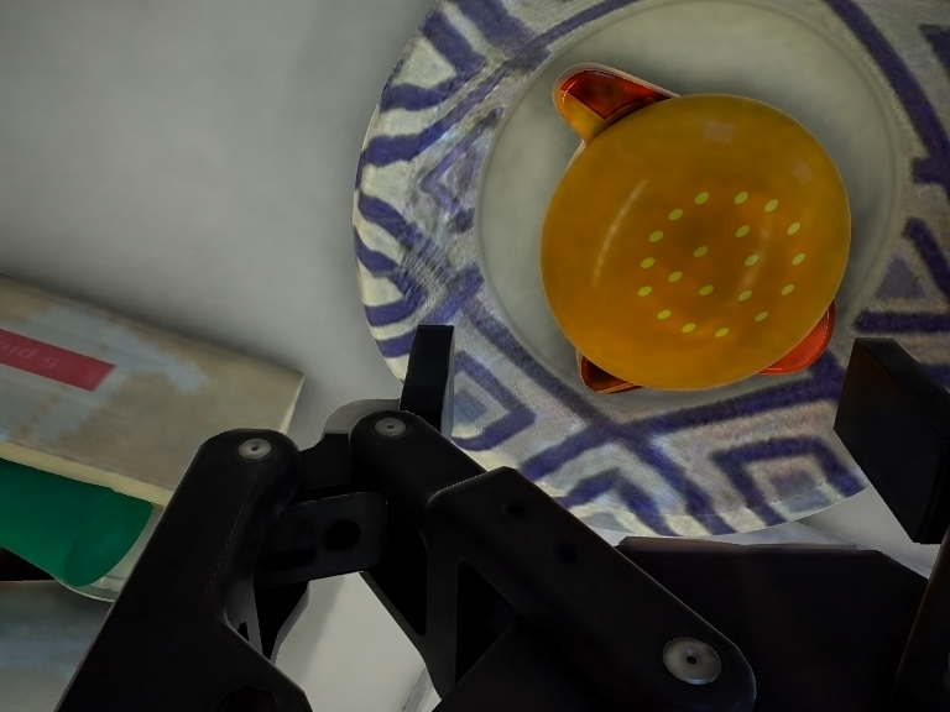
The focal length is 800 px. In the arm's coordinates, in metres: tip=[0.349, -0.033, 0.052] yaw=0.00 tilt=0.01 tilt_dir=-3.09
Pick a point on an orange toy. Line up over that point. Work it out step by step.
Orange toy: at (654, 294)
Where the gripper would land: (629, 323)
Error right in the image ≈ 0.005 m
Error up in the image ≈ 0.008 m
Image right, in the arm's axes = (cos(yaw), sin(yaw)) = (cos(0.00), sin(0.00)) = (1.000, 0.000)
Image up, in the arm's axes = (-sin(yaw), cos(yaw)) = (0.000, 1.000)
Move = error right × image right + error up × image up = 0.005 × (1.000, 0.000) + 0.008 × (0.000, 1.000) = (0.005, 0.008) m
Target = tip + move = (0.349, -0.033) + (0.005, 0.008) = (0.354, -0.025) m
Length of the move = √(0.005² + 0.008²) = 0.009 m
Lined up to begin with (within 0.02 m)? 0.009 < 0.02, so yes
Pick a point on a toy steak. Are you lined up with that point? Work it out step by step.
Toy steak: at (606, 103)
Where the gripper would land: (629, 323)
Error right in the image ≈ -0.007 m
Error up in the image ≈ 0.046 m
Image right, in the arm's axes = (cos(yaw), sin(yaw)) = (cos(0.00), sin(0.00)) = (1.000, 0.000)
Image up, in the arm's axes = (-sin(yaw), cos(yaw)) = (0.000, 1.000)
Move = error right × image right + error up × image up = -0.007 × (1.000, 0.000) + 0.046 × (0.000, 1.000) = (-0.007, 0.046) m
Target = tip + move = (0.349, -0.033) + (-0.007, 0.046) = (0.342, 0.013) m
Length of the move = √((-0.007)² + 0.046²) = 0.047 m
Lined up (within 0.02 m)? 0.047 ≥ 0.02, so no
